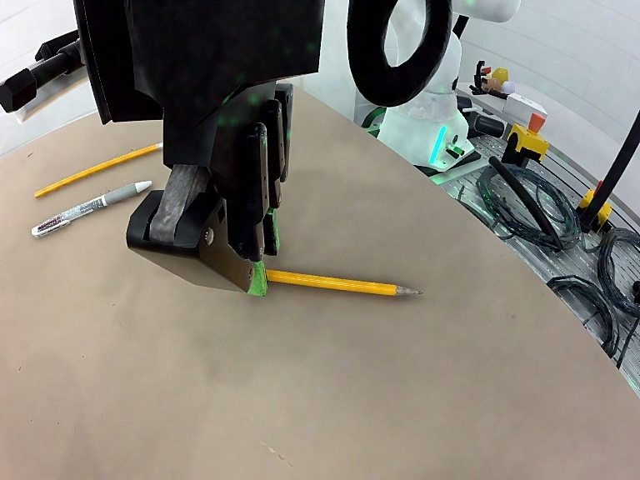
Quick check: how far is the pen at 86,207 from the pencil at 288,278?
Approximately 21.5 centimetres.
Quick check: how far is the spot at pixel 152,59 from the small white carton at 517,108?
Approximately 87.8 centimetres.
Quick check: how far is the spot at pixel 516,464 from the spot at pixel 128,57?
Approximately 26.3 centimetres.
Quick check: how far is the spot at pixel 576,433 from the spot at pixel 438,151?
Approximately 50.0 centimetres.
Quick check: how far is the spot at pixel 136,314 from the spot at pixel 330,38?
Approximately 167.7 centimetres.
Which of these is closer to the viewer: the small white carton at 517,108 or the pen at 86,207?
The pen.
